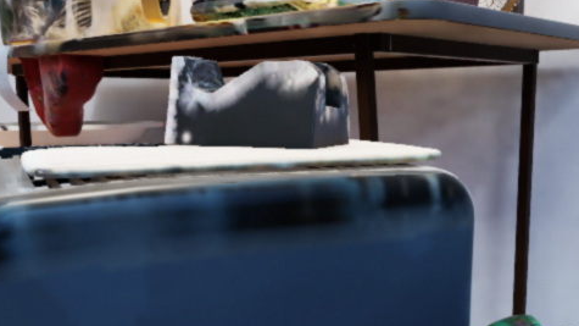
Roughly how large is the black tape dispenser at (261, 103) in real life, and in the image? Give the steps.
Actual span: about 16.4 cm
Edge pixels: (169, 100), (348, 106)
Span in pixels = sqrt((348 - 169)^2 + (106 - 100)^2) = 179 px
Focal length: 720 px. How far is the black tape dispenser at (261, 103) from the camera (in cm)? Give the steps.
Depth = focal length * actual span / span in pixels = 720 * 16.4 / 179 = 66.0 cm
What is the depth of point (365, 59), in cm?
87.2
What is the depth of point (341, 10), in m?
0.770
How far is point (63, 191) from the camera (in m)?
0.436
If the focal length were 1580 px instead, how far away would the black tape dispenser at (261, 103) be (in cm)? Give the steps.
Depth = focal length * actual span / span in pixels = 1580 * 16.4 / 179 = 144.8 cm
